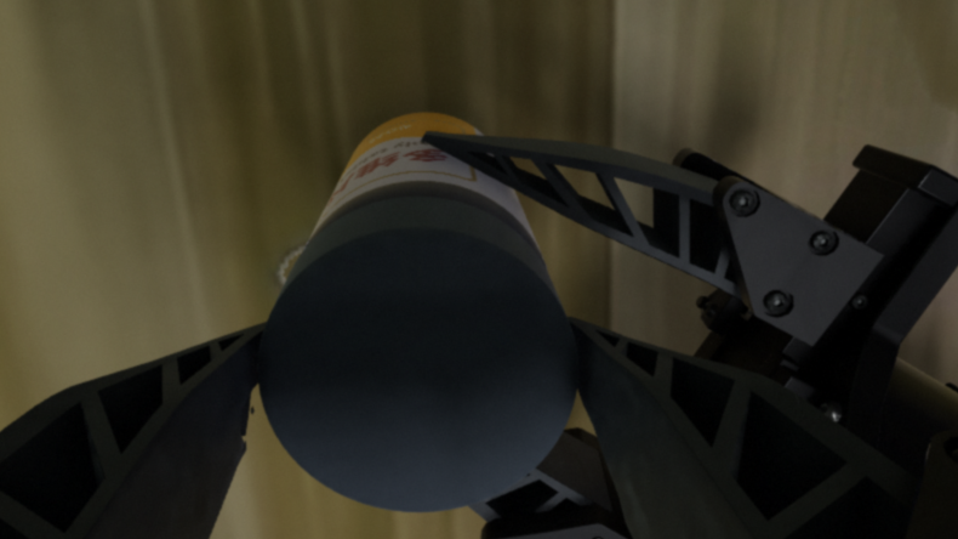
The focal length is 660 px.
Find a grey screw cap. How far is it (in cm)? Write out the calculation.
Location: (375, 335)
Endpoints: (351, 211), (474, 503)
Span in the image = sqrt((474 - 351)^2 + (503 - 211)^2) = 317 px
Actual span ≈ 5.3 cm
Depth = focal length * actual span / span in the image = 660 * 5.3 / 317 = 11.0 cm
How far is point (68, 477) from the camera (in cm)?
7.8
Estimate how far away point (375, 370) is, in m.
0.105
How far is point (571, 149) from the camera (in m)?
0.145
